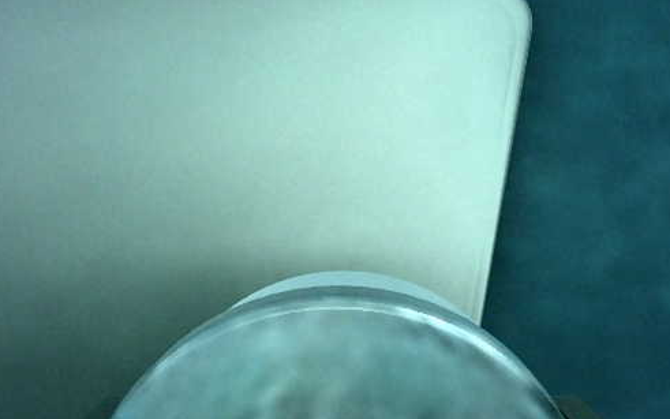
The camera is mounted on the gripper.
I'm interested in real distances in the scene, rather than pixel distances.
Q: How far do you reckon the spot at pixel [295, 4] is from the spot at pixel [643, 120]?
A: A string stretched from the spot at pixel [295, 4] to the spot at pixel [643, 120] would measure 10.1cm.
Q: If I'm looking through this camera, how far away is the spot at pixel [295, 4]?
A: The z-distance from the camera to the spot at pixel [295, 4] is 14.1cm.
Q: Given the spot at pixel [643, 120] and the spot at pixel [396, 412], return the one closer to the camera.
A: Of the spot at pixel [643, 120] and the spot at pixel [396, 412], nearest the camera position is the spot at pixel [396, 412].
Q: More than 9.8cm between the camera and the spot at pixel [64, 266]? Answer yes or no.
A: Yes.
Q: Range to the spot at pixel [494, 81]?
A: The spot at pixel [494, 81] sits 14.1cm from the camera.
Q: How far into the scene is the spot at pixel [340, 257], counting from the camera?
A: In camera coordinates, the spot at pixel [340, 257] has a depth of 14.8cm.
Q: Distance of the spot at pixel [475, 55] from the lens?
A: The spot at pixel [475, 55] lies at roughly 14.1cm from the camera.
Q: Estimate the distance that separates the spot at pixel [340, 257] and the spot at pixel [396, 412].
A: Measured point to point, the spot at pixel [340, 257] and the spot at pixel [396, 412] are 8.0cm apart.
